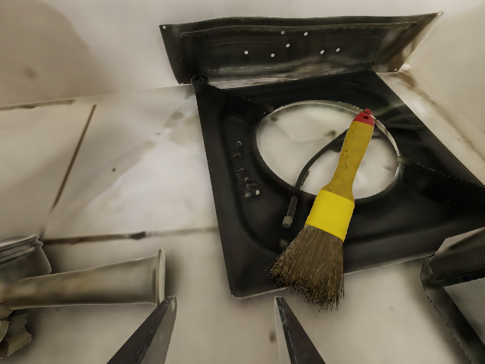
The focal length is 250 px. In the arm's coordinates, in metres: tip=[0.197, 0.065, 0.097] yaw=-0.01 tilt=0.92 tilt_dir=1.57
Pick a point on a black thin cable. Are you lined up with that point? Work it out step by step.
Black thin cable: at (313, 159)
Spot straight below the gripper: (235, 328)
Gap right in the image ≈ 0.066 m
Gap up in the image ≈ 0.127 m
Image right, in the arm's axes = (cos(yaw), sin(yaw)) = (cos(-0.01), sin(-0.01)) = (1.000, -0.010)
Image up, in the arm's axes = (-sin(yaw), cos(yaw)) = (0.010, 1.000)
Move = gap right × image right + gap up × image up = 0.066 × (1.000, -0.010) + 0.127 × (0.010, 1.000) = (0.067, 0.126) m
New position = tip + move = (0.197, 0.065) + (0.067, 0.126) = (0.264, 0.191) m
Length of the move = √(0.067² + 0.126²) = 0.143 m
Lined up (within 0.02 m)? 0.143 ≥ 0.02, so no
